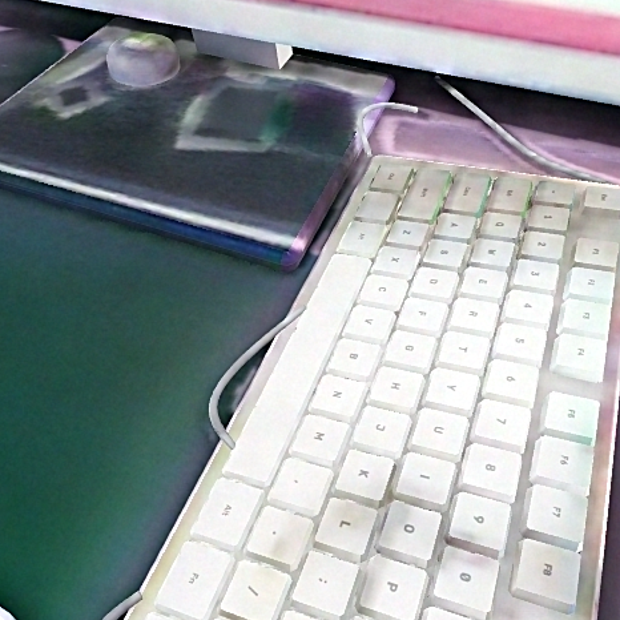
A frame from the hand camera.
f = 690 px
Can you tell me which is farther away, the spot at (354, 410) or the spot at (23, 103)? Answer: The spot at (23, 103).
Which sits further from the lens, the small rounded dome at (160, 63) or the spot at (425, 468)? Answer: The small rounded dome at (160, 63).
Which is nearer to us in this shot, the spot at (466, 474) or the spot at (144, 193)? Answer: The spot at (466, 474).
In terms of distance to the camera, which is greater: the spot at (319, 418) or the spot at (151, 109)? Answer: The spot at (151, 109).
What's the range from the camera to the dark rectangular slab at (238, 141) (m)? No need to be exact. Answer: 0.36 metres.
